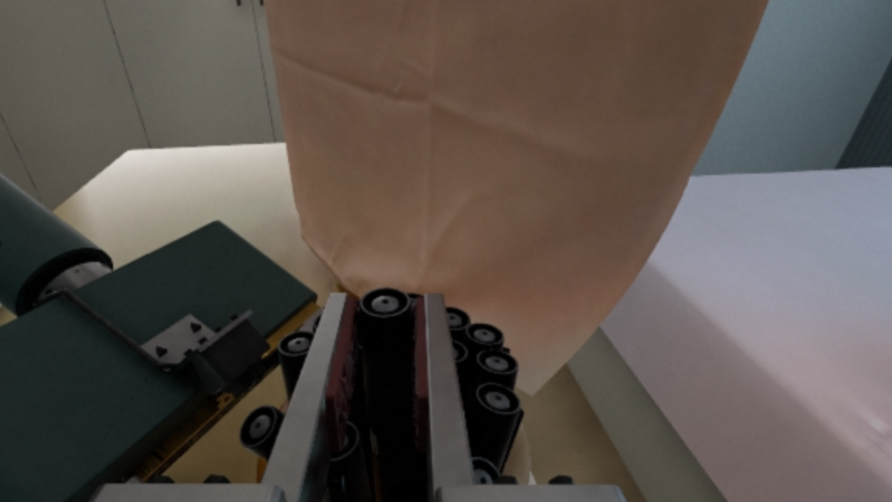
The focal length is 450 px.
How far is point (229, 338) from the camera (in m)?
0.176
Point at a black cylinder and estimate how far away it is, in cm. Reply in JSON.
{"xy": [378, 310], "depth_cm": 11.7}
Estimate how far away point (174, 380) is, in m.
0.188
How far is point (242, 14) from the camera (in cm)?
163.4
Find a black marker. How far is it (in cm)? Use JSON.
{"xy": [400, 485], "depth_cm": 15.4}
